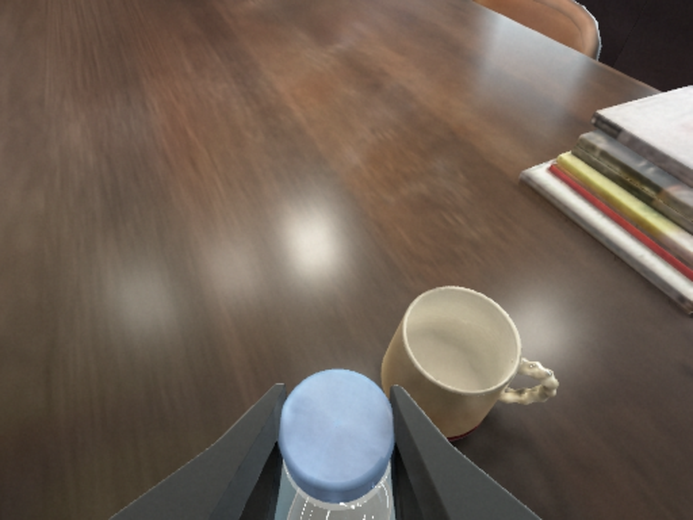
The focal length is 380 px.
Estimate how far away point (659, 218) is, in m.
0.420
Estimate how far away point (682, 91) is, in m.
0.522
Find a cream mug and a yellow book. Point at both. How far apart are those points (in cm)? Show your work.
Cream mug: at (466, 378), depth ≈ 32.8 cm
Yellow book: at (586, 175), depth ≈ 46.9 cm
Difference in the image plane ≈ 28.0 cm
Depth difference = 46.9 − 32.8 = 14.1 cm
Distance = √(difference in the image plane² + depth difference²) = √(28.0² + 14.1²) = 31.3 cm
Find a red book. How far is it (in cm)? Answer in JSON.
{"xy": [667, 255], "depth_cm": 40.3}
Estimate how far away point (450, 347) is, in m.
0.345
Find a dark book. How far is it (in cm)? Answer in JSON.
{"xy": [674, 218], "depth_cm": 41.3}
